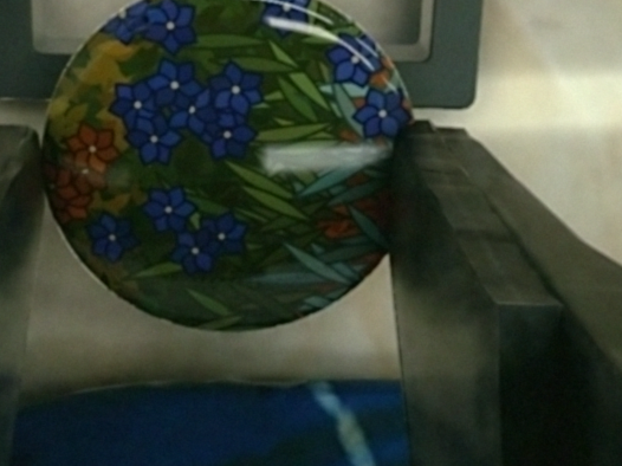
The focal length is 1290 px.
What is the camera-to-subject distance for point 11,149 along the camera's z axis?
0.135 m

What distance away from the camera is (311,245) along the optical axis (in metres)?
0.151

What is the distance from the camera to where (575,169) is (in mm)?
203

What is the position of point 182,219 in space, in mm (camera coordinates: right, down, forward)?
(-15, -2, 148)

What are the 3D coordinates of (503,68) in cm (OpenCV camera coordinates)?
(2.9, -2.5, 19.8)

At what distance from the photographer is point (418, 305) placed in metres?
0.134

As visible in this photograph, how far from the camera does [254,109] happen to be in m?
0.143

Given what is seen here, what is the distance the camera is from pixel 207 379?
206 millimetres

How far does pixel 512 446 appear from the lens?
9.9 centimetres

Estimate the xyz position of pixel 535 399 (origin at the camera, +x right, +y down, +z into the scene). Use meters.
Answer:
(0.016, 0.012, 0.099)

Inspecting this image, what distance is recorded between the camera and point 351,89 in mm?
143

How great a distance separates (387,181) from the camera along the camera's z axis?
14.8 centimetres
